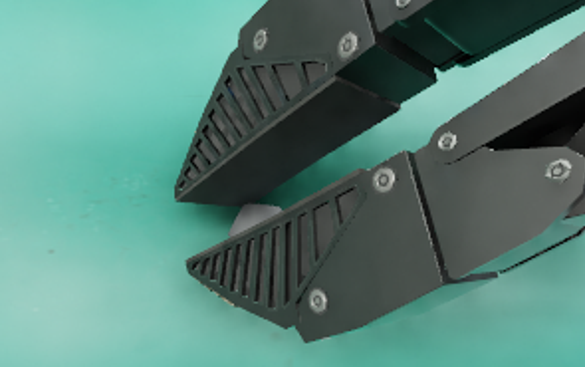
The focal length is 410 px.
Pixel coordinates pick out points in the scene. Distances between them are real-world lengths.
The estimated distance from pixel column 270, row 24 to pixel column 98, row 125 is 78 millimeters.
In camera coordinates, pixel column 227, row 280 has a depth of 105 millimeters.
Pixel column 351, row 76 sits 88 millimeters from the camera.
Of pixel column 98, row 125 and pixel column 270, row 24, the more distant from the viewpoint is pixel column 98, row 125.
